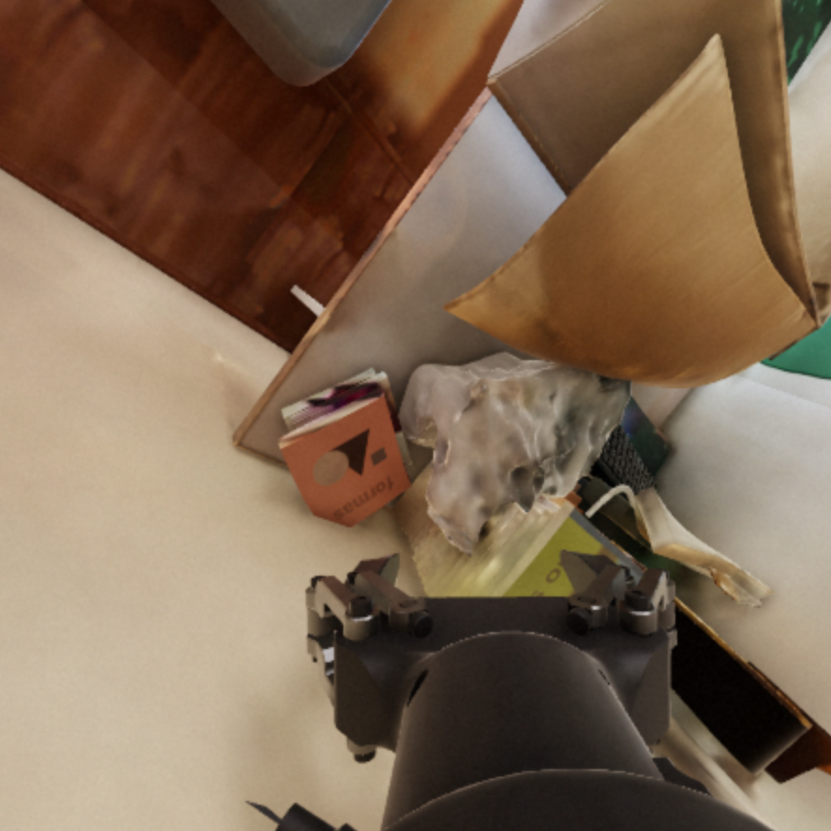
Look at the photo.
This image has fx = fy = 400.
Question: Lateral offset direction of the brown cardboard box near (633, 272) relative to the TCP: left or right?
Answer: Right.

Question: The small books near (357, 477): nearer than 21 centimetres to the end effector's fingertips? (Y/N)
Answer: Y.

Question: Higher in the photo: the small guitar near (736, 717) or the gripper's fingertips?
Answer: The gripper's fingertips.

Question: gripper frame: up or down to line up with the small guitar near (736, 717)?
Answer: Down.

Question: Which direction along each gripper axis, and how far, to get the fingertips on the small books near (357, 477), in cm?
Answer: 10 centimetres to the left, 3 centimetres up and 11 centimetres forward.

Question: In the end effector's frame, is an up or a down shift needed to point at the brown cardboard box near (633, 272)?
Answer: Up.

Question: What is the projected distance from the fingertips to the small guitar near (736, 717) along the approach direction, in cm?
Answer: Approx. 14 centimetres.

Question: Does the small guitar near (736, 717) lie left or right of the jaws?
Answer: Right.

